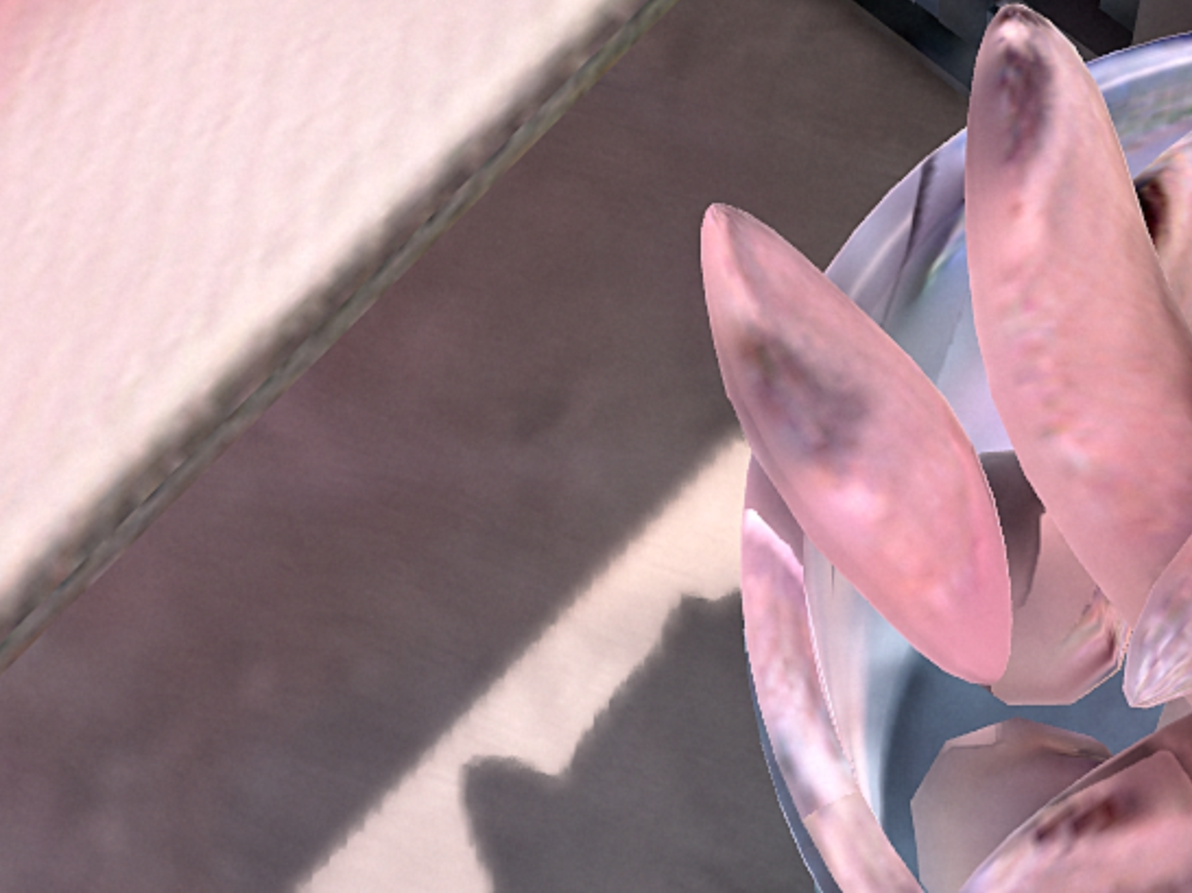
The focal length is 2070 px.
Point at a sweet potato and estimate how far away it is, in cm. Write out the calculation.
Pixel: (837, 446)
Endpoints: (705, 211), (1006, 662)
Apparent size = sqrt((1006 - 705)^2 + (662 - 211)^2) = 542 px
True size ≈ 9.0 cm
Depth = focal length * true size / apparent size = 2070 * 9.0 / 542 = 34.4 cm
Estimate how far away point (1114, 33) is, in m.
0.545
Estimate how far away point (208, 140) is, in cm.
29.2
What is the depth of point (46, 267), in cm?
28.8
